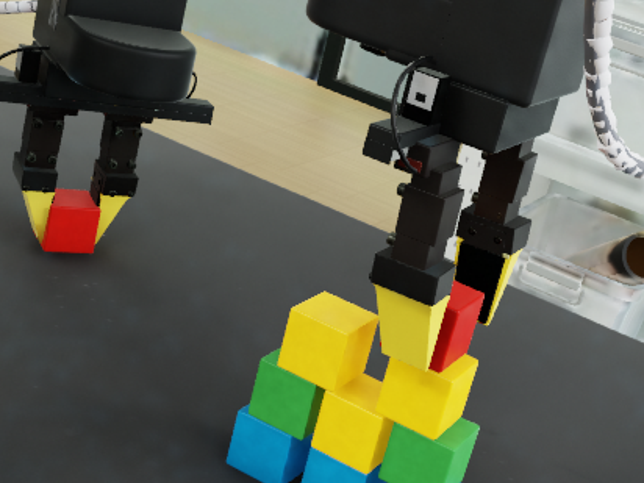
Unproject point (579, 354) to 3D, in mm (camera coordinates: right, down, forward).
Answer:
(170, 74, 769)

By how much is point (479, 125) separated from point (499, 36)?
0.033 meters

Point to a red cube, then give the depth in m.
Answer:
(80,232), 0.725 m

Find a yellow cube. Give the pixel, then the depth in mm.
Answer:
[344,343], 509 mm

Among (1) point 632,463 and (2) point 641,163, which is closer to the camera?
(2) point 641,163

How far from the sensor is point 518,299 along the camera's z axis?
2.732ft

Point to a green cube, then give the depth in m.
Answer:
(424,479), 0.507 m

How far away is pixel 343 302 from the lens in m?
0.536

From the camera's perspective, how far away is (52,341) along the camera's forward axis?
628mm

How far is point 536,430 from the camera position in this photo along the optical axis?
2.157 ft

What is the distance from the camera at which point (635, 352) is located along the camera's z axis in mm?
793

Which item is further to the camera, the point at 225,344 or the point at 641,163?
the point at 225,344

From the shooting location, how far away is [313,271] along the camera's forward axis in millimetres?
794

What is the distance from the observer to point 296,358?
523 millimetres

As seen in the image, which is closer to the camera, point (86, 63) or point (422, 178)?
point (422, 178)

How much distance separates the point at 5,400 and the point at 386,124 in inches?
9.95

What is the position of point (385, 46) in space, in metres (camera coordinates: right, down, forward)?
(0.024, -0.074, 0.449)

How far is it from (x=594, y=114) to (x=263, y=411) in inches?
8.97

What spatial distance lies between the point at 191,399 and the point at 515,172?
0.699 feet

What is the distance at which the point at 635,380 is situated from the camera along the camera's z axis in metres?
0.751
